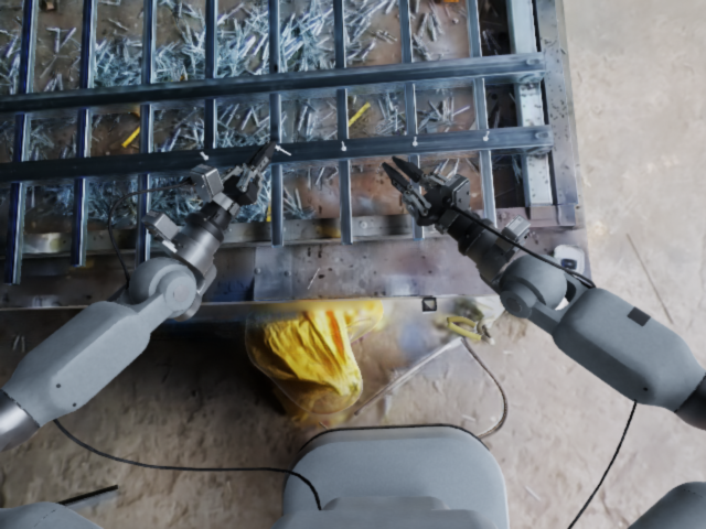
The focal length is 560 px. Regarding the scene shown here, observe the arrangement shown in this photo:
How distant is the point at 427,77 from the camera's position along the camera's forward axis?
1.039 metres

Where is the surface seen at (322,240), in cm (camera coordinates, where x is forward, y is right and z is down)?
(106.8, -5.8, -4.5)

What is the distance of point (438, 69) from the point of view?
1.039 metres

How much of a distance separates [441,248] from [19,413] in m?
0.720

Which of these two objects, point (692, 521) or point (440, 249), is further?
point (440, 249)

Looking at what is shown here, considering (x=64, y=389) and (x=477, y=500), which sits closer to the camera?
(x=64, y=389)

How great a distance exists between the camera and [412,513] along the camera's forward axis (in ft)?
2.277

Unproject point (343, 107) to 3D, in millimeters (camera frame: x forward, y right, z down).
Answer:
(1051, -17, -293)

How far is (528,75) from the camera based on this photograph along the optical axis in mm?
1036

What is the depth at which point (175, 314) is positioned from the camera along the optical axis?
2.818 ft

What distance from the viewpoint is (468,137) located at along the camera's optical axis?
1.013 metres

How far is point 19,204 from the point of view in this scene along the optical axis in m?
1.074

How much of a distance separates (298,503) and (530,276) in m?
0.924

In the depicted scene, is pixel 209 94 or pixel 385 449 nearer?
pixel 209 94

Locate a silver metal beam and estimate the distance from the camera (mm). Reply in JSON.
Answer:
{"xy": [533, 164], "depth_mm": 1037}

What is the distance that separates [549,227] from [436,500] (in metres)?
0.516

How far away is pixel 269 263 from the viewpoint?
1085mm

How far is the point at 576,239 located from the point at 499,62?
357 mm
